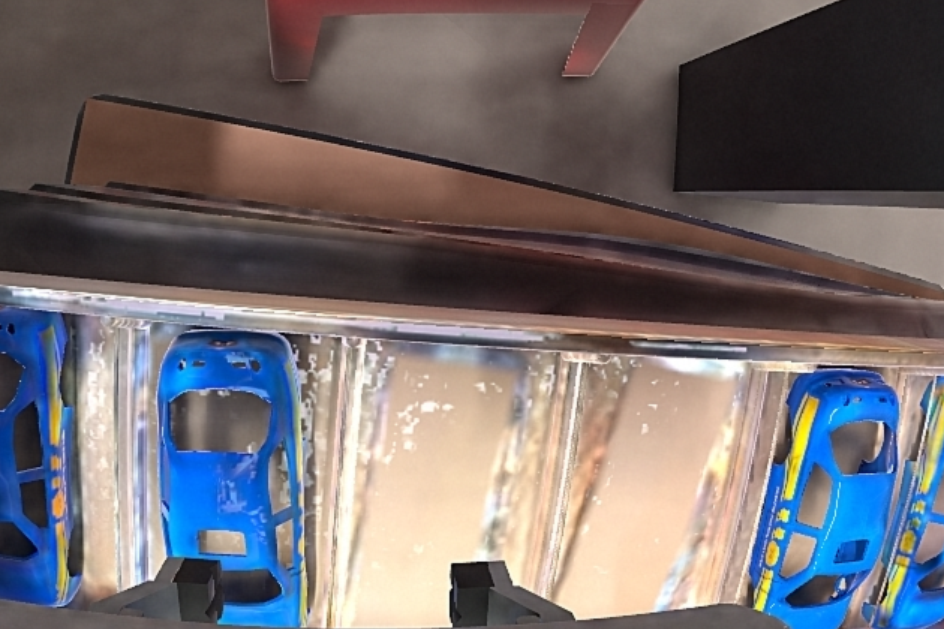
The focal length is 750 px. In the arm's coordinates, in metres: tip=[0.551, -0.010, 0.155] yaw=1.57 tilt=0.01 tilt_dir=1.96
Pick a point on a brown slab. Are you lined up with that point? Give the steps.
Brown slab: pixel (289, 131)
Where the gripper would land: (343, 487)
Offset right in the picture: about -0.038 m
Offset up in the picture: about 0.146 m
Picture right, in the arm's axes = (cos(yaw), sin(yaw)) = (cos(1.57), sin(1.57)) = (0.001, 1.000)
Picture up, in the arm's axes = (-sin(yaw), cos(yaw)) = (-1.000, 0.001)
Move = offset right * picture right + offset up * picture up = -0.038 * (0.001, 1.000) + 0.146 * (-1.000, 0.001) = (-0.146, -0.038) m
Target = tip + move = (0.551, -0.010) + (-0.146, -0.038) = (0.405, -0.048) m
Length of the move = sqrt((-0.146)^2 + (-0.038)^2) = 0.151 m
Lined up (within 0.02 m)? 0.151 >= 0.02, so no
